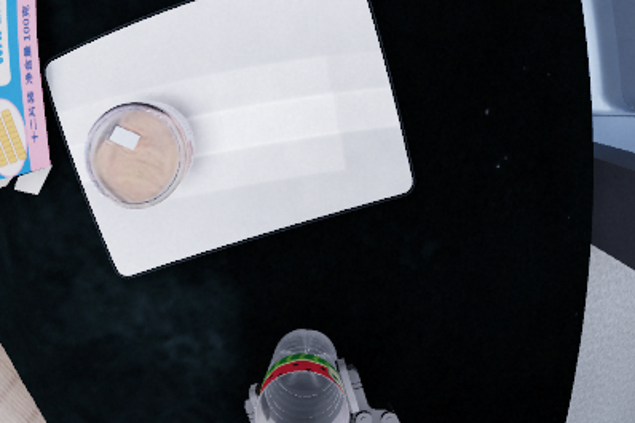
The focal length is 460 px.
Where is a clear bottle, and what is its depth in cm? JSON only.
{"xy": [295, 383], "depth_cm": 26.6}
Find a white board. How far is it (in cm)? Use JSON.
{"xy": [268, 168], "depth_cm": 40.1}
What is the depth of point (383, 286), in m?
0.47
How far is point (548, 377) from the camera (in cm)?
54.8
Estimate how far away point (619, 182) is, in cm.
55.0
